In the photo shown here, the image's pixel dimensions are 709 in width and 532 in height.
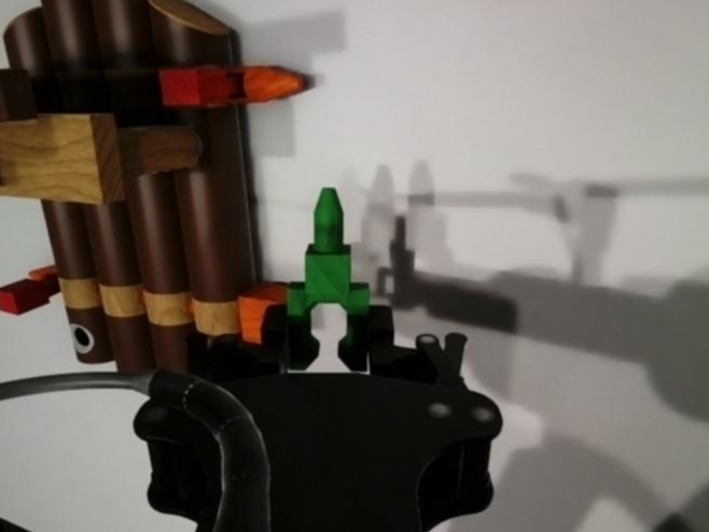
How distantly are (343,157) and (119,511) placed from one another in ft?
1.019

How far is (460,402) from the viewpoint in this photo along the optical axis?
145mm

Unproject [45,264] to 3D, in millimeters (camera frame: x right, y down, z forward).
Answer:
(-185, -1, 342)

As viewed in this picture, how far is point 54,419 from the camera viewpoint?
1.287 ft

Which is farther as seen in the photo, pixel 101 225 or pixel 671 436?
pixel 101 225

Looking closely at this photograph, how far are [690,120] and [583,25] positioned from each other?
4.5 cm

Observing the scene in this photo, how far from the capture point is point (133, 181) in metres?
0.252

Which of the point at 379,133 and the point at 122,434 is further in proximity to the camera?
the point at 122,434

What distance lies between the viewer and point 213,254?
0.248m

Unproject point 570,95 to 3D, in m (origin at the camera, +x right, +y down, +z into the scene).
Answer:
(0.073, -0.057, 0.193)

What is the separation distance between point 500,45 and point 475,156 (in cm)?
3.9

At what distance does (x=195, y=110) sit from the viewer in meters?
0.228

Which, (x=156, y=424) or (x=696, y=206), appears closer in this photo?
(x=156, y=424)

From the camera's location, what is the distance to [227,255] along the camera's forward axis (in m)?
0.250

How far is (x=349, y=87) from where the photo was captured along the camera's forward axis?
0.739 feet

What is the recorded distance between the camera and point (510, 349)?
0.758 feet

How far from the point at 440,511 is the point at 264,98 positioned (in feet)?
0.530
